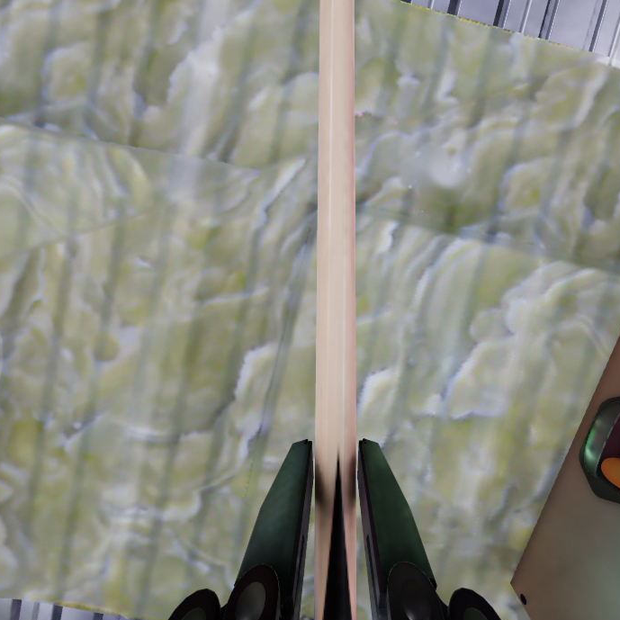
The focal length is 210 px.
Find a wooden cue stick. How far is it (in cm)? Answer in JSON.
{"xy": [332, 578], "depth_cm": 7.4}
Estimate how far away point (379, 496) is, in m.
0.063
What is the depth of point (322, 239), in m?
0.070
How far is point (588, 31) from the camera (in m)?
0.186
